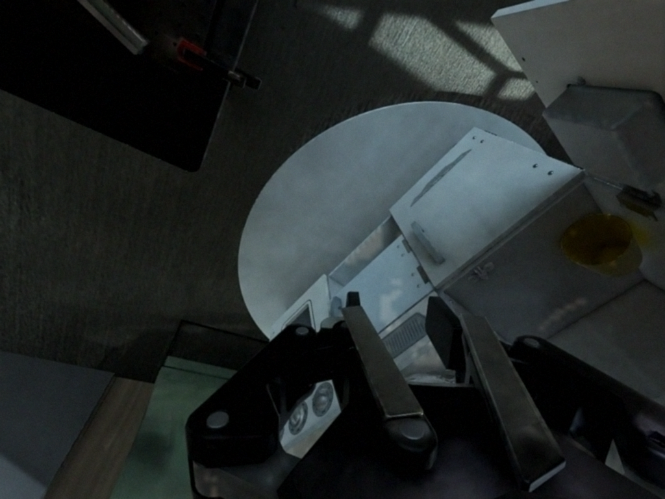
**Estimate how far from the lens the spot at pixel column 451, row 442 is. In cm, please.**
It's roughly 7.3 cm from the lens.

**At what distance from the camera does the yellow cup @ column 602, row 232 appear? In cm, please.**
About 43.8 cm.

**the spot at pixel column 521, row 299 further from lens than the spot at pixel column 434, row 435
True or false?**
True.

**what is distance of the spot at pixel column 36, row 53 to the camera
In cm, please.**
It's 43.2 cm away.

